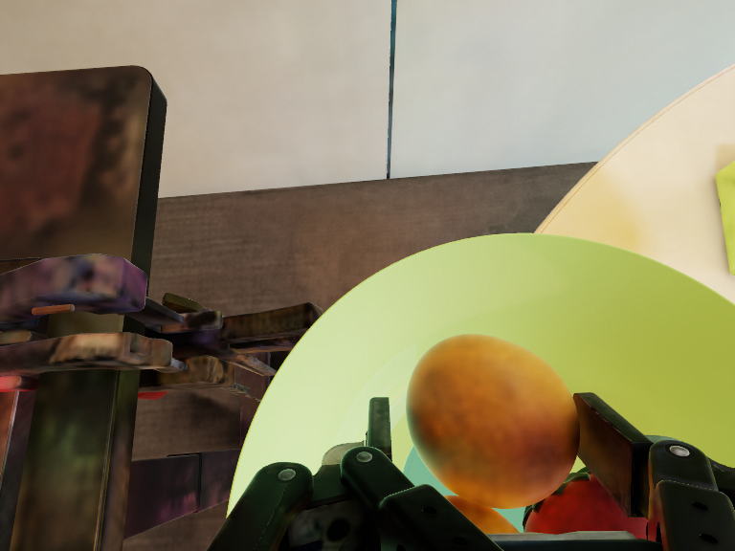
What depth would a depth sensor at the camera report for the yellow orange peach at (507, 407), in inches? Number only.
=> 5.2
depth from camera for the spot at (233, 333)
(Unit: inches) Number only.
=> 11.7
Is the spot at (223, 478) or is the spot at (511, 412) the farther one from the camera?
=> spot at (223, 478)
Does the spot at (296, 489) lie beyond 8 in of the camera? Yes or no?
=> No.
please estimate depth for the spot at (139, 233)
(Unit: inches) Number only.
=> 10.6
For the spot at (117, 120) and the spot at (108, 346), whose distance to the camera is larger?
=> spot at (117, 120)
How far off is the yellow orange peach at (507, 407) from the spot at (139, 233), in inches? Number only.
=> 9.2
